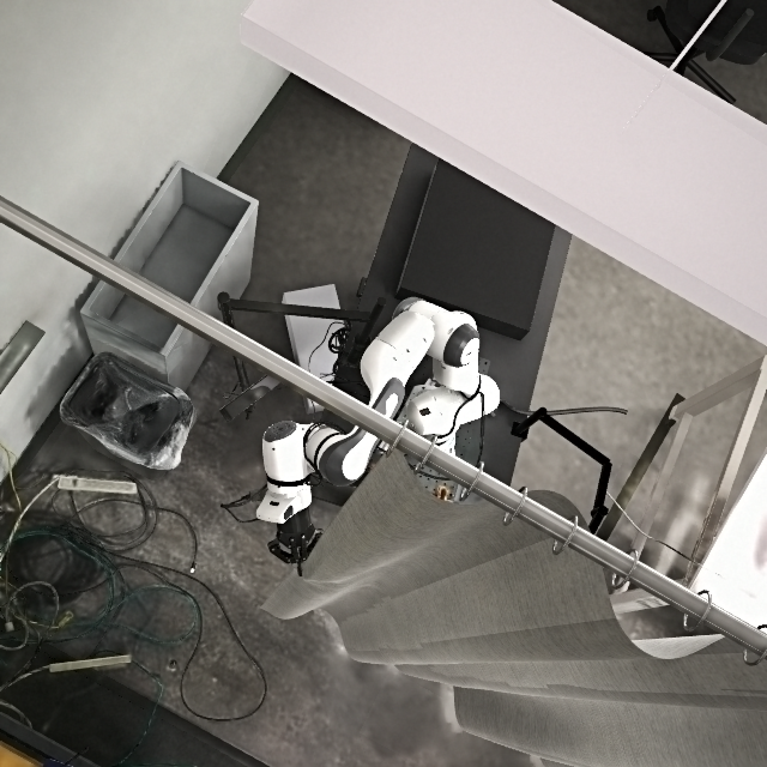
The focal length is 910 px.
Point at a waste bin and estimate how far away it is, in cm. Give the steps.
Position in the image: (156, 435)
Opposite edges: (73, 384), (184, 445)
Size in pixels = sqrt((184 - 73)**2 + (445 - 384)**2) = 127 px
True size ~ 39.9 cm
Depth = focal length * true size / size in pixels = 910 * 39.9 / 127 = 285.9 cm
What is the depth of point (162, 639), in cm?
321.4
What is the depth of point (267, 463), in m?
1.872
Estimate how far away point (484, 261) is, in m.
2.831
